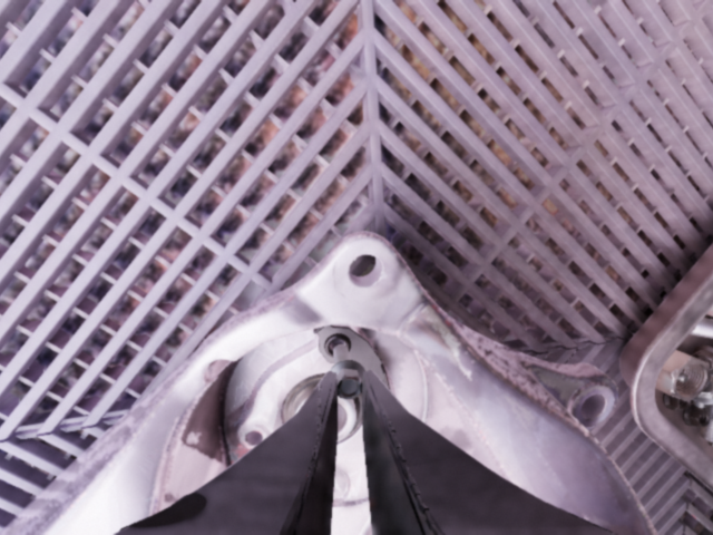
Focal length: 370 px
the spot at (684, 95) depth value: 19.2 cm
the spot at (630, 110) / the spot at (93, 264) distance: 26.0 cm
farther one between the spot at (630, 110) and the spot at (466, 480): The spot at (630, 110)
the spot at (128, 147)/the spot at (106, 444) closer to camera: The spot at (106, 444)
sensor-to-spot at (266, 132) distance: 17.3 cm
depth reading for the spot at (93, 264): 15.4 cm
